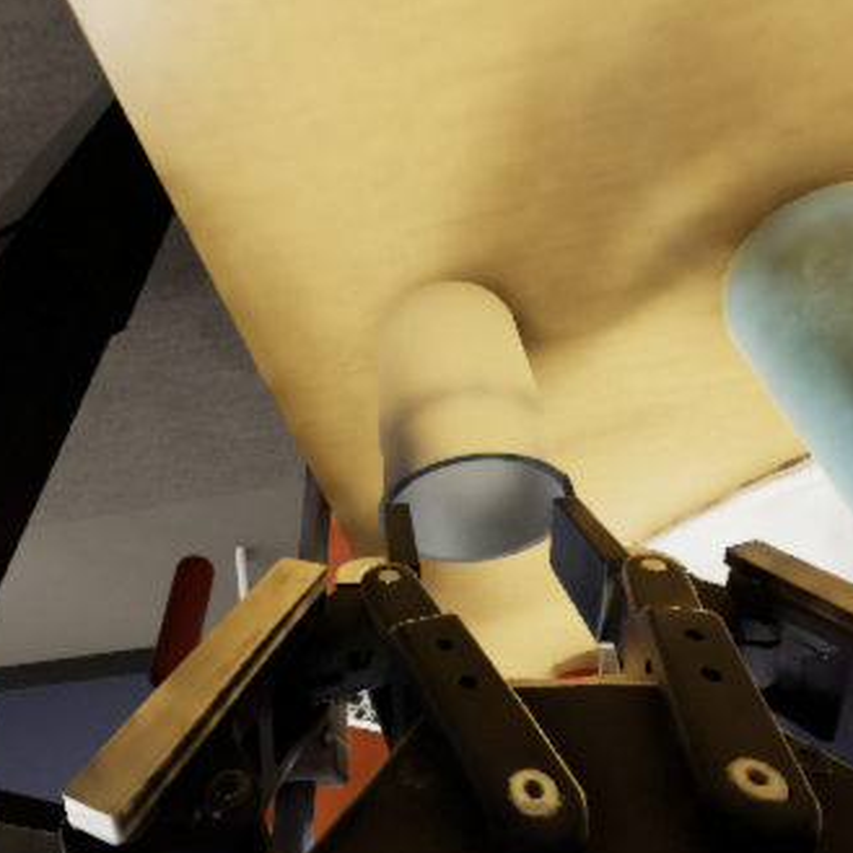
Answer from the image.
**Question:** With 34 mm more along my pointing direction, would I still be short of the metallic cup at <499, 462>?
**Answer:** Yes.

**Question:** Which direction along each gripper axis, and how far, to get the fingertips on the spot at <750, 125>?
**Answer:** Roughly 84 mm right, 114 mm up and 38 mm forward.

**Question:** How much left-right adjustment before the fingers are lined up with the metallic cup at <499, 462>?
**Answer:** That's 15 mm right.

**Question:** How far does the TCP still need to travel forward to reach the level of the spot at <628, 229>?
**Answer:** Approximately 55 mm.

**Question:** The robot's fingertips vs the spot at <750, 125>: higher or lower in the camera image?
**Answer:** The robot's fingertips are lower in the camera image.

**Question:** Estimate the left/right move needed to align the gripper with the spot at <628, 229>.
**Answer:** It's 57 mm right.

